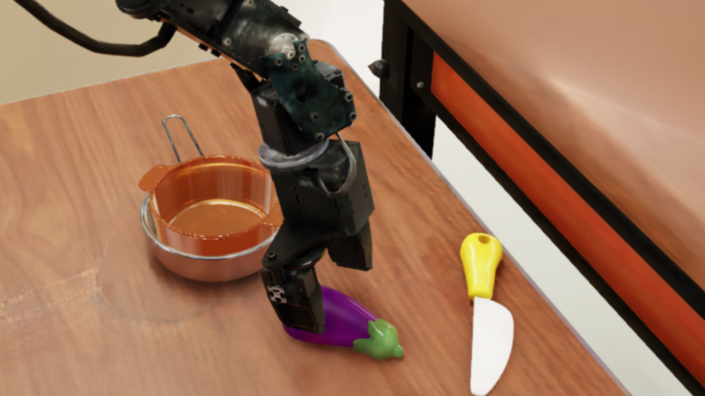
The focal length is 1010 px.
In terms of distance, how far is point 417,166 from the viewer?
76.3cm

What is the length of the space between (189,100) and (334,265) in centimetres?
22.5

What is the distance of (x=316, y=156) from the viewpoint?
0.546 m

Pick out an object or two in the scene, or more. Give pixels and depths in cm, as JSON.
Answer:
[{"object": "yellow-handled knife", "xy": [489, 360], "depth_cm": 61.1}]

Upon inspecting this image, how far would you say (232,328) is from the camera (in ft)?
2.070

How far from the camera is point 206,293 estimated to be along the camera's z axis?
0.654m

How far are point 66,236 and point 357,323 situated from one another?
0.713 ft

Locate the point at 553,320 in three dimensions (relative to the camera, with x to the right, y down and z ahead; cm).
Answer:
(12.8, 7.8, 64.2)

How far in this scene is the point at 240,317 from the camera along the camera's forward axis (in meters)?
0.638

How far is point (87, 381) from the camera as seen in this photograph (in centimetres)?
59.5

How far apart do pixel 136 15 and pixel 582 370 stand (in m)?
0.337

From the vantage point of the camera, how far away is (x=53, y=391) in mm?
589

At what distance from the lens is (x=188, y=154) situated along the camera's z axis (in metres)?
0.767

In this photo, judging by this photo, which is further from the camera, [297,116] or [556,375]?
[556,375]

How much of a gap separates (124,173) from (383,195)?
191 mm

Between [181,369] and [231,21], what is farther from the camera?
[181,369]

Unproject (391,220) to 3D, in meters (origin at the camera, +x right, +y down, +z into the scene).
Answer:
(0.027, 0.016, 0.713)
